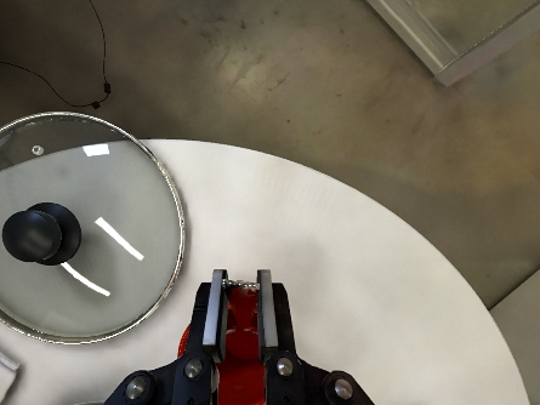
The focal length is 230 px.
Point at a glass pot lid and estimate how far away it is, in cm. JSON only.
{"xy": [83, 235], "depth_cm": 22.1}
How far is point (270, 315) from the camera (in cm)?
9.2
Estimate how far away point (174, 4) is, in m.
0.909
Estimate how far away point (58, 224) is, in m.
0.212
